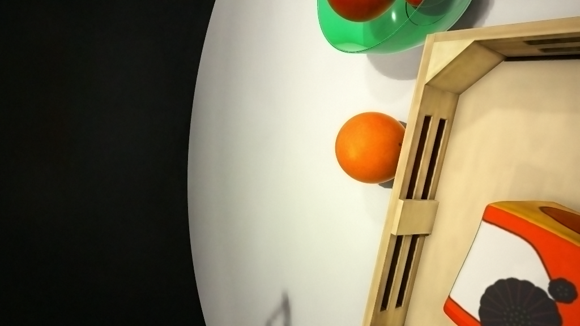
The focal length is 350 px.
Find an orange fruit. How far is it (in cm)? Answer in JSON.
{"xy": [375, 158], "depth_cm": 30.9}
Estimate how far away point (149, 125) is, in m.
1.037
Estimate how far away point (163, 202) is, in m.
1.082
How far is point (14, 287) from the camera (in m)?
0.901
